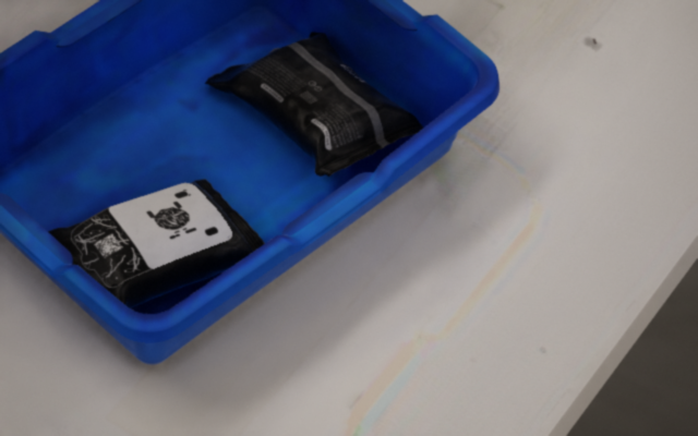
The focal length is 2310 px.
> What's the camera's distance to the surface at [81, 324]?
Looks like 1.45 m.
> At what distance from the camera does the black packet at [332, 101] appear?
Close to 1.53 m.
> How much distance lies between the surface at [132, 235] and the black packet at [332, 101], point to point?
~0.18 m
